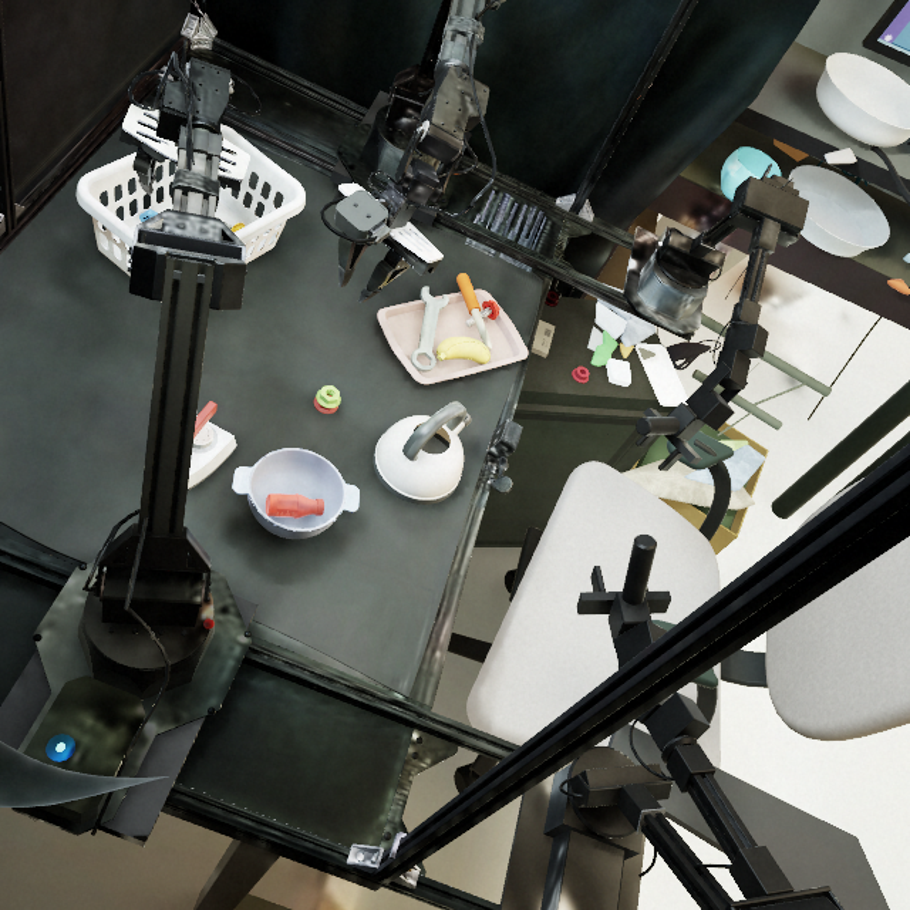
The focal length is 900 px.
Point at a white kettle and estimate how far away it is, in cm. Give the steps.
Position in the image: (404, 457)
Endpoints: (411, 503), (425, 415)
Apparent size = sqrt((425 - 411)^2 + (503 - 415)^2) = 89 px
True size: about 11.9 cm
Distance from the camera = focal length * true size / apparent size = 900 * 11.9 / 89 = 120.3 cm
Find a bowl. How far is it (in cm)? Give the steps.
Position in the image: (272, 472)
Endpoints: (267, 454), (326, 528)
Apparent size = sqrt((326 - 267)^2 + (528 - 454)^2) = 95 px
True size: about 12.2 cm
Distance from the camera = focal length * true size / apparent size = 900 * 12.2 / 95 = 115.6 cm
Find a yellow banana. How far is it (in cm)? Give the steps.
Position in the image: (454, 346)
Endpoints: (438, 347), (489, 351)
Apparent size = sqrt((489 - 438)^2 + (351 - 347)^2) = 51 px
True size: about 8.2 cm
Distance from the camera = focal length * true size / apparent size = 900 * 8.2 / 51 = 144.7 cm
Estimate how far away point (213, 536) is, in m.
1.084
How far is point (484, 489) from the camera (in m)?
1.261
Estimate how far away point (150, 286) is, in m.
0.767
